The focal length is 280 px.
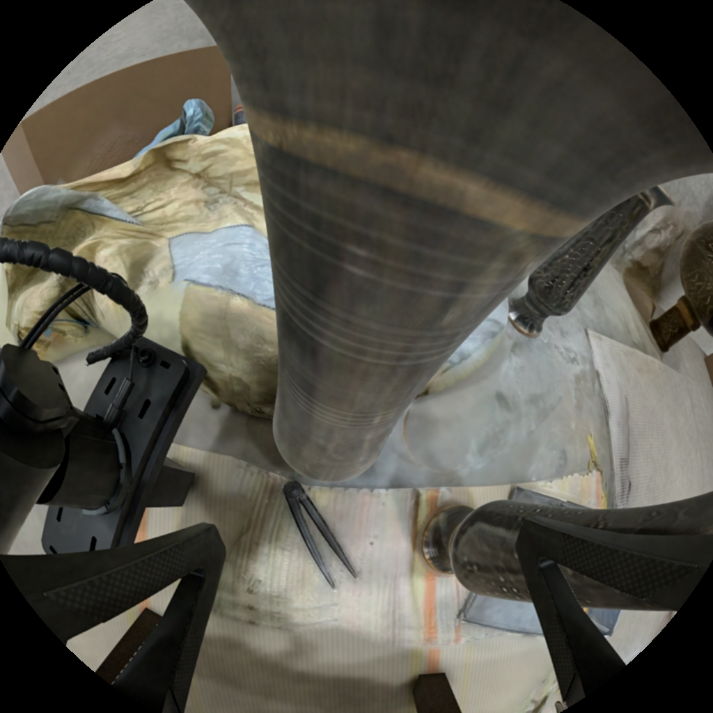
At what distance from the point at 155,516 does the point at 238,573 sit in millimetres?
112

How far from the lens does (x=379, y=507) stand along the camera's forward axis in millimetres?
279

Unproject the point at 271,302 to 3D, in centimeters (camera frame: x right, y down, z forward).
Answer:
(-8.4, -5.3, 26.7)

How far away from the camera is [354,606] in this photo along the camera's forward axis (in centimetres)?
22.0

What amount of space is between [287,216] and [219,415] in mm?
316

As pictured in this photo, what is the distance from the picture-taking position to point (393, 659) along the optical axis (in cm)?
18.7

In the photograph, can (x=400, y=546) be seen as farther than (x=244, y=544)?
Yes

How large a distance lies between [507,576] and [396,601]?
6.53 inches

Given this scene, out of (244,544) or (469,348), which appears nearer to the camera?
(244,544)

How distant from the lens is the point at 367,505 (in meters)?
0.28

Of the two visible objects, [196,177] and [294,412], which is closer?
[294,412]

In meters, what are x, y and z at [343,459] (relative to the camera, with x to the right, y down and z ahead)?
(-0.007, 0.057, 0.150)

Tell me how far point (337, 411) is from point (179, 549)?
2.48 inches

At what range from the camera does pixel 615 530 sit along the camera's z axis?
0.08 metres

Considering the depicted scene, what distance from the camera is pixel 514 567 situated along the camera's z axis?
127mm

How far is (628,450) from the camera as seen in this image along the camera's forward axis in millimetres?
360

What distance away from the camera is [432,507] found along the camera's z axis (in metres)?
0.29
